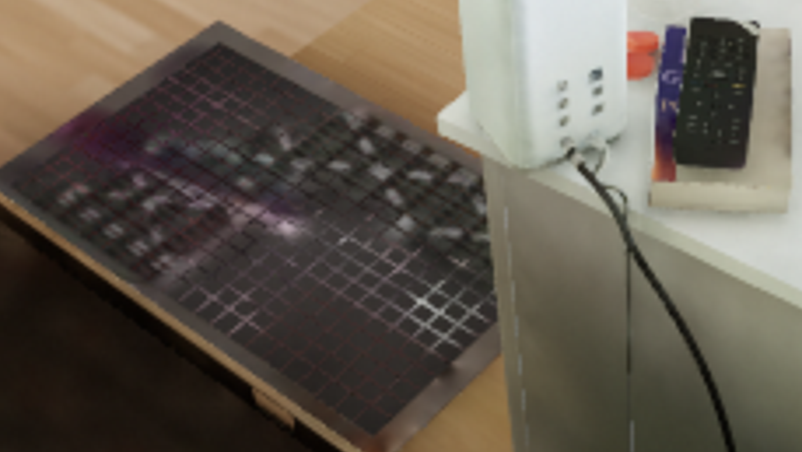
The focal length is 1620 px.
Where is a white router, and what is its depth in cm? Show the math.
Position in the image: (541, 61)
Endpoints: (462, 35), (626, 20)
Span in pixels = √((626 - 462)² + (35 - 20)²) = 165 px
Physical span ≈ 12.8 cm
Distance = focal length × physical span / span in pixels = 1620 × 12.8 / 165 = 125.7 cm
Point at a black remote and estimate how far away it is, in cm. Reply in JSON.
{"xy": [709, 89], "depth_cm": 124.9}
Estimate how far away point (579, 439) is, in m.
1.49
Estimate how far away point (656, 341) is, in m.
1.32
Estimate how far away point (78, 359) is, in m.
1.97
